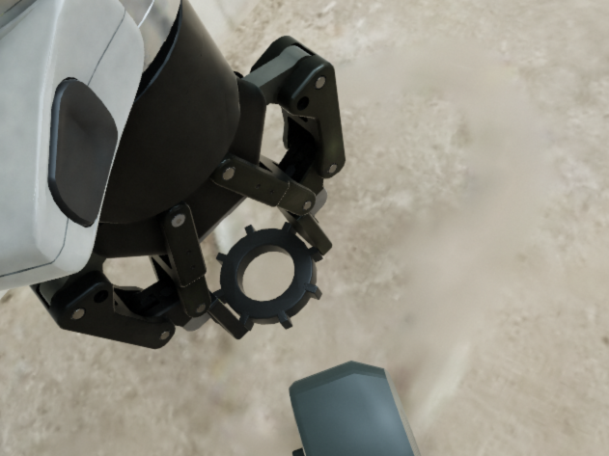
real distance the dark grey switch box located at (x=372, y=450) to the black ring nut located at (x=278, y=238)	10.8 cm
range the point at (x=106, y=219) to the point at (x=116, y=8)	8.5 cm
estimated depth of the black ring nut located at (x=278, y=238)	38.3 cm
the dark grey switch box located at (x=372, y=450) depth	37.8 cm
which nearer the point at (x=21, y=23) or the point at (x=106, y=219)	the point at (x=21, y=23)
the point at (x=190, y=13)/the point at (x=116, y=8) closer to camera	the point at (x=116, y=8)
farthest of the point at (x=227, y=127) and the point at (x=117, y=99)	the point at (x=227, y=127)
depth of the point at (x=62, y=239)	17.3 cm
